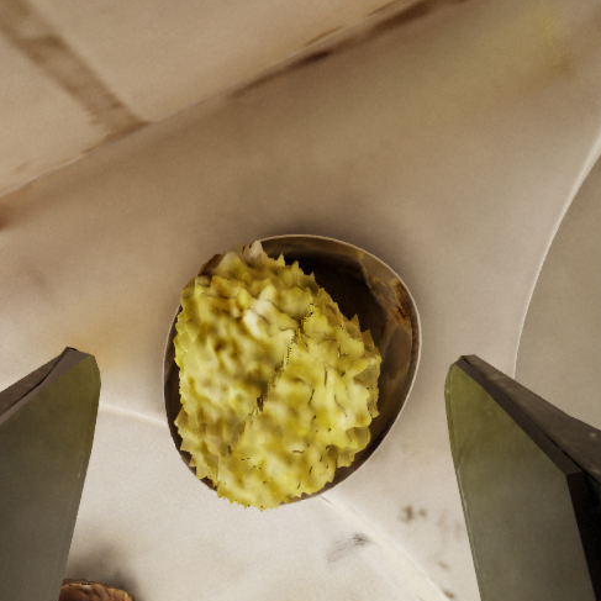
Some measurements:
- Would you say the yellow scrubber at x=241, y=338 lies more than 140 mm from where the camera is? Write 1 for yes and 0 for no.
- 1
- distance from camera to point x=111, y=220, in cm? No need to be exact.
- about 24 cm
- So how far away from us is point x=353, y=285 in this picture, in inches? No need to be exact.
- about 10 in
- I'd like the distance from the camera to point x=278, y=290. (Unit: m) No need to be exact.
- about 0.21 m
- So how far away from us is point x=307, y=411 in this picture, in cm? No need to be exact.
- about 22 cm
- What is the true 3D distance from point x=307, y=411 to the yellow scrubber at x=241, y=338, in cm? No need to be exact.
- about 3 cm
